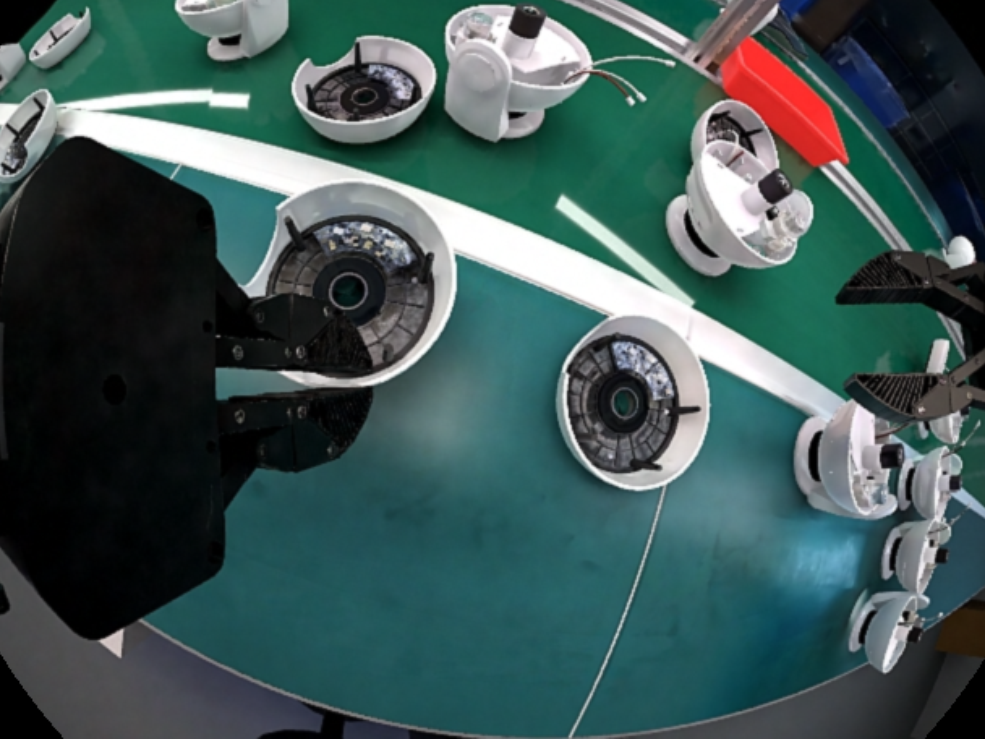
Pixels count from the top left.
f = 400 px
(1) What's the left/right, up/down, in/out move that gets the jaws onto the white cover located at <366, 76>? Round it.
Solution: 2 inches left, 11 inches up and 3 inches forward, gripper frame.
